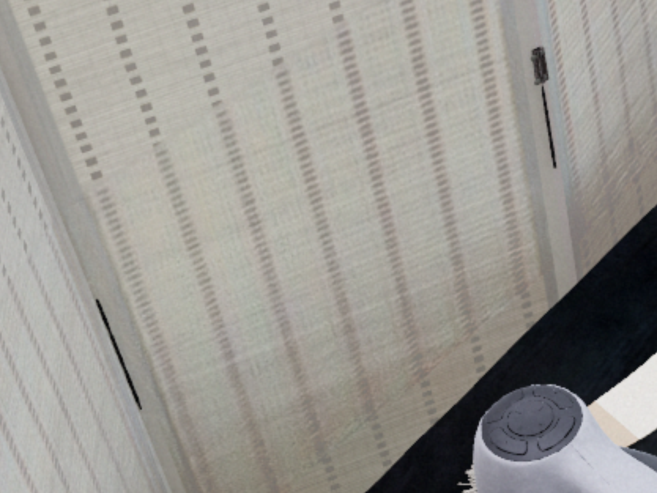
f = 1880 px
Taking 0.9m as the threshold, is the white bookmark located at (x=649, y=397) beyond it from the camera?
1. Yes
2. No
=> 1
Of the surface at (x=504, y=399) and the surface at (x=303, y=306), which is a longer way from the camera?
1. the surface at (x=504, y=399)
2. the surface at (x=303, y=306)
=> 2
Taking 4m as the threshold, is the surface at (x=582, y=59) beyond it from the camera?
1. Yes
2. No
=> 2
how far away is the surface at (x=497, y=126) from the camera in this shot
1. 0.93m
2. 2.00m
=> 2
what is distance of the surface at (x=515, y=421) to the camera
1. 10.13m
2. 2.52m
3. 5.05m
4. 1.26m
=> 4
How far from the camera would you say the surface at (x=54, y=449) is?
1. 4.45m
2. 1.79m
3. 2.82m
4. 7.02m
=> 2
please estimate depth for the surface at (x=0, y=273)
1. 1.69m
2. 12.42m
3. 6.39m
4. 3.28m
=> 1
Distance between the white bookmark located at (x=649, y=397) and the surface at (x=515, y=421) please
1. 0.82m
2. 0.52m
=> 2
